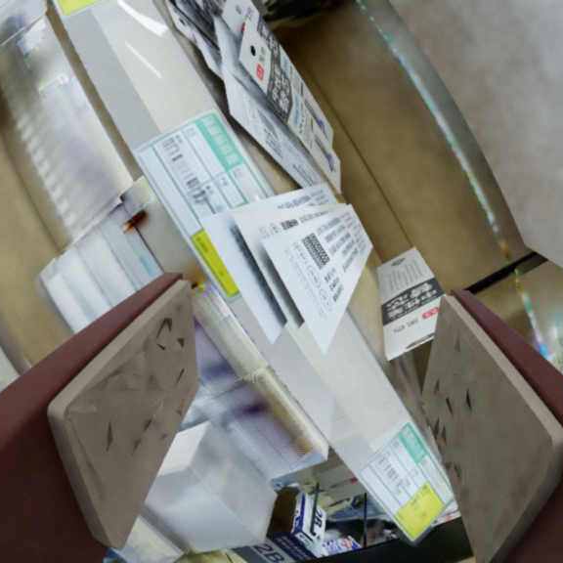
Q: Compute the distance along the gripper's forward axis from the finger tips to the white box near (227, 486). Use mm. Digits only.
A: 136
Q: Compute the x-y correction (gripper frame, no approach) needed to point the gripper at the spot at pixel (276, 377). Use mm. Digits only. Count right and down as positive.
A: (-35, 131)
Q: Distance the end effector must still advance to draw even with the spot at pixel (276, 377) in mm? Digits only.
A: 198
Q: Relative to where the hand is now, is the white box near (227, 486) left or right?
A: left
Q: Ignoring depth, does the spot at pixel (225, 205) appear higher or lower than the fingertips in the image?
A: higher
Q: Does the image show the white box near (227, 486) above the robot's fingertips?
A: no
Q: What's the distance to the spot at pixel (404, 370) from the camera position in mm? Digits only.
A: 223
